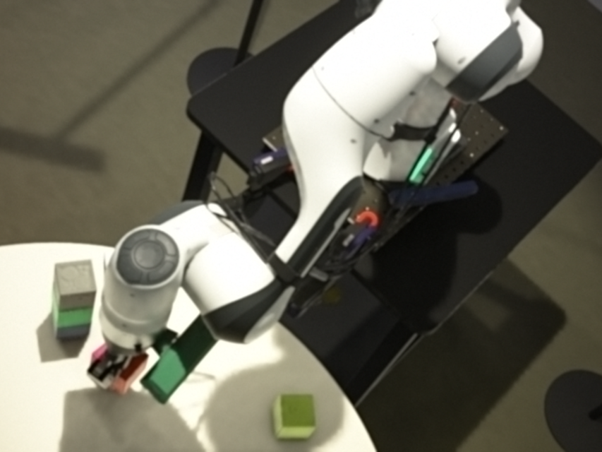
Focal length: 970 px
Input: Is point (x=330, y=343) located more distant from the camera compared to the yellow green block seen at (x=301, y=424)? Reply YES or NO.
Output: YES
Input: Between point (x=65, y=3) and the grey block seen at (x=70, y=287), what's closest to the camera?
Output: the grey block seen at (x=70, y=287)
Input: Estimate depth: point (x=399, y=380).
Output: roughly 241 cm
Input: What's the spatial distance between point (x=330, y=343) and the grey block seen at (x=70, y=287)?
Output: roughly 88 cm
